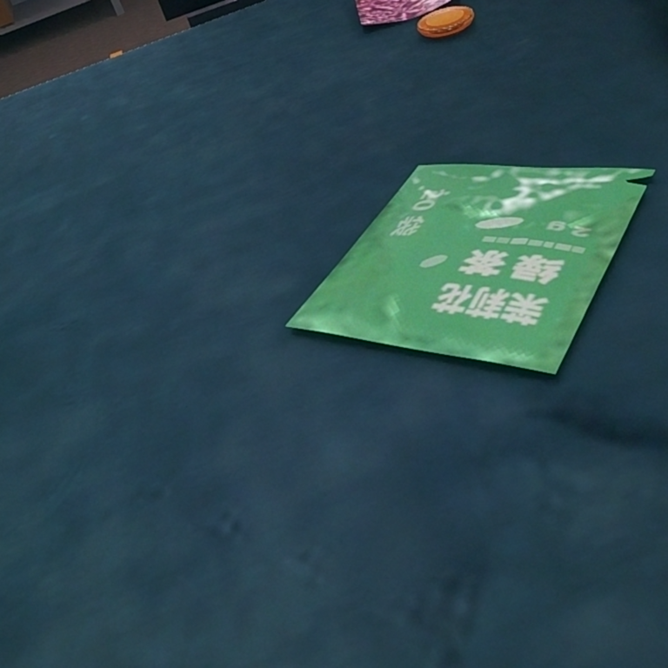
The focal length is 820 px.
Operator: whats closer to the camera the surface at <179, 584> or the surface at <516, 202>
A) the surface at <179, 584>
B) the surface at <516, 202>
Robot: A
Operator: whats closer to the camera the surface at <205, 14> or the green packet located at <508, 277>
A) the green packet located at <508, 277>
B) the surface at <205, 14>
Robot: A
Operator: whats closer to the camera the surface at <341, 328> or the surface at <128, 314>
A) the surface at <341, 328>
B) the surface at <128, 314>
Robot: A
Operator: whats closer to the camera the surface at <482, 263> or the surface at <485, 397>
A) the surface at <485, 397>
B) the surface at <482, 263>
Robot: A
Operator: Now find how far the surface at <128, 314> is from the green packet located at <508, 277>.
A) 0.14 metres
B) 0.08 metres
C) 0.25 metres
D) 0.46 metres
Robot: A
